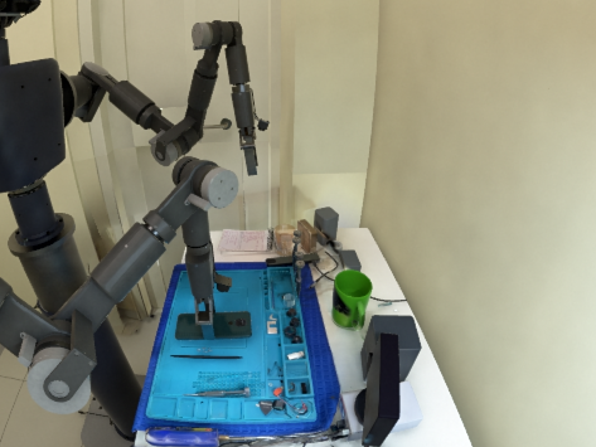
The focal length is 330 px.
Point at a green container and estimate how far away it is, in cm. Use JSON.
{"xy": [353, 309], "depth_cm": 64.9}
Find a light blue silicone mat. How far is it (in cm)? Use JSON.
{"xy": [195, 382], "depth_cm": 55.8}
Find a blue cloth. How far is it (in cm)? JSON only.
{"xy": [325, 383], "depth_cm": 55.5}
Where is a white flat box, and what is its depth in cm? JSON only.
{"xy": [353, 432], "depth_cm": 43.3}
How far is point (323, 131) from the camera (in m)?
0.958
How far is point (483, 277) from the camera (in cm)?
49.2
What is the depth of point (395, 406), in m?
0.357
